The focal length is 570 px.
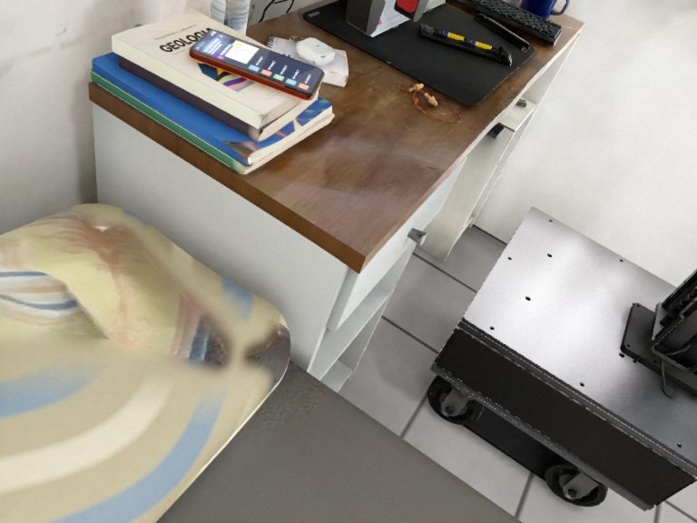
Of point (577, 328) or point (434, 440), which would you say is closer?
point (577, 328)

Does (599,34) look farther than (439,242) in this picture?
No

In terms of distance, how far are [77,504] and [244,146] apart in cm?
42.1

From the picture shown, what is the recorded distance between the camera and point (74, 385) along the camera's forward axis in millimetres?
518

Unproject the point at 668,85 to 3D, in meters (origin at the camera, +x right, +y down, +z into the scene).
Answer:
(0.860, -0.472, 1.523)

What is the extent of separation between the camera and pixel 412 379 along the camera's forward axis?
1.50 metres

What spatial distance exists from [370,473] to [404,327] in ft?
3.09

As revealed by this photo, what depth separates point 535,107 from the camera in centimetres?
169.6

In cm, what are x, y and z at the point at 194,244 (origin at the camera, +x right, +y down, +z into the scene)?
(-22.2, -2.4, 81.8)

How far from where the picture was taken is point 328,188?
2.394 ft

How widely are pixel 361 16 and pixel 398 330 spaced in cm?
100.3

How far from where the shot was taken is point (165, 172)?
76.7 centimetres

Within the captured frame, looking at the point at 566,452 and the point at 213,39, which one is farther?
the point at 566,452

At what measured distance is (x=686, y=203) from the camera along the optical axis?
5.420ft

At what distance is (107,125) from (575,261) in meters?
1.08

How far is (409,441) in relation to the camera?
1365 mm

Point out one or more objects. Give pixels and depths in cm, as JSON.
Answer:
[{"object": "phone", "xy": [257, 65], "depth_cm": 74.1}, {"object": "blue exercise book", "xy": [252, 152], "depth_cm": 69.1}, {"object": "paperback", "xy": [229, 120], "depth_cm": 71.1}]

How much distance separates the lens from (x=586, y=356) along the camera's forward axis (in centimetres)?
114.9
